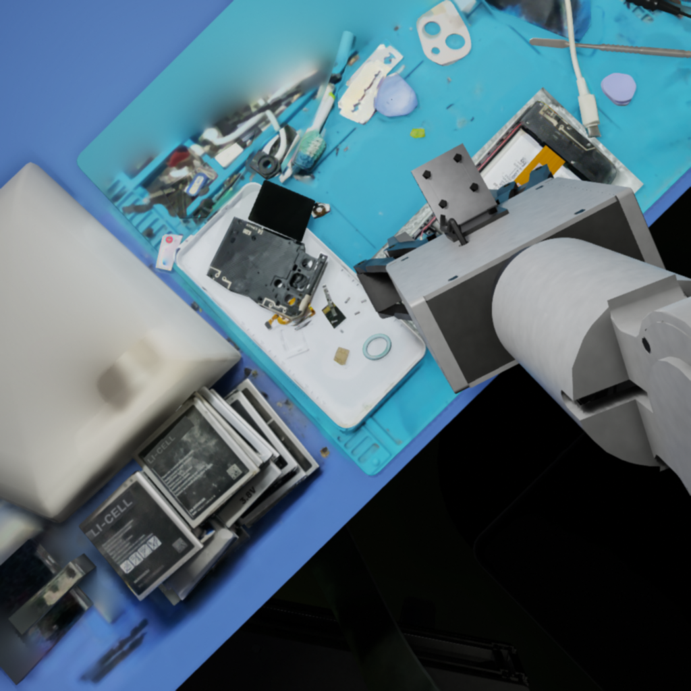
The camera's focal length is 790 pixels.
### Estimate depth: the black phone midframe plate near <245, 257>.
About 523 mm.

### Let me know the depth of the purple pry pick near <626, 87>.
About 516 mm.

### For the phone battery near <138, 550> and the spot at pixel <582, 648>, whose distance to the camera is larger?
The spot at pixel <582, 648>.

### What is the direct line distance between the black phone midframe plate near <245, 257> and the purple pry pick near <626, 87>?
About 272 mm.

